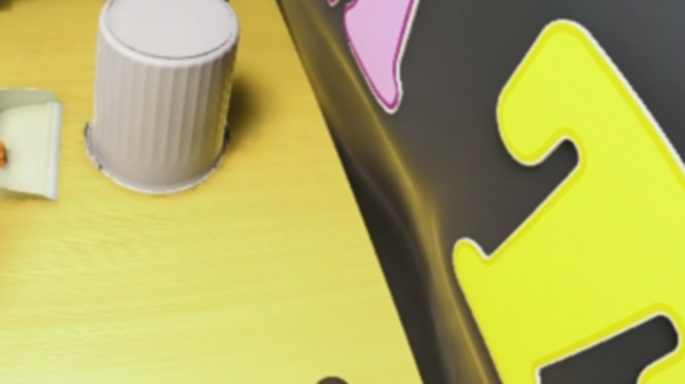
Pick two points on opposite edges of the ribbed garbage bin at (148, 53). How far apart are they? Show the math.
Physical size ≈ 19.7 cm
Opposite edges: (95, 80), (230, 92)
Size in pixels = √((230 − 95)² + (92 − 80)²) = 136 px
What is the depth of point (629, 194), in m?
0.254
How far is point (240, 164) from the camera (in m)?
0.894
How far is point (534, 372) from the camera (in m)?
0.381
